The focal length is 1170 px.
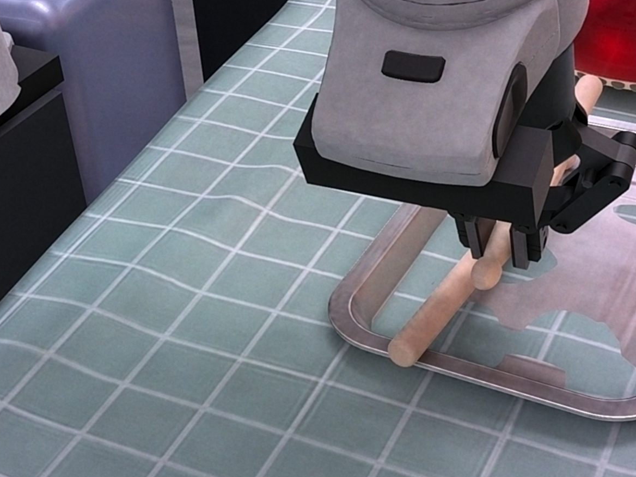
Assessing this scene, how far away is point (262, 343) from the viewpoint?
61.8 centimetres

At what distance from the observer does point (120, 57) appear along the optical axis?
3.350 ft

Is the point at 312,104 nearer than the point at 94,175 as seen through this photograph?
Yes

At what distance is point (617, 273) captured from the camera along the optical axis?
2.123ft

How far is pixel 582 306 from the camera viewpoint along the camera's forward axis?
2.054 feet

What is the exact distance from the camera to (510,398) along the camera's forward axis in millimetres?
575

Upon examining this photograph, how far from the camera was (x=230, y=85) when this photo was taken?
83.6 centimetres

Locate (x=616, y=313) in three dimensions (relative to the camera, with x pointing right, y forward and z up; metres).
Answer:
(0.158, 0.620, -0.040)

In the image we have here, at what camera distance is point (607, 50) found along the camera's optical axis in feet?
2.542

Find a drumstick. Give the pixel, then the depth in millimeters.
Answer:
(421,327), 573 millimeters

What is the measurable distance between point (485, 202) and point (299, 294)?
246 millimetres

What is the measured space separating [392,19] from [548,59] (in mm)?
57

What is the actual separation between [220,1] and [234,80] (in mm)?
400

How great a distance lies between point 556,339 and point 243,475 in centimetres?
17.8

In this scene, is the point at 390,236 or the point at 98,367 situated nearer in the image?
the point at 98,367

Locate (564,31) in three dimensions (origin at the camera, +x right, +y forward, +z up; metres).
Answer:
(0.088, 0.419, 0.074)

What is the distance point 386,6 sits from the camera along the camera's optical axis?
0.402m

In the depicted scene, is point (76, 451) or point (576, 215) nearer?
point (576, 215)
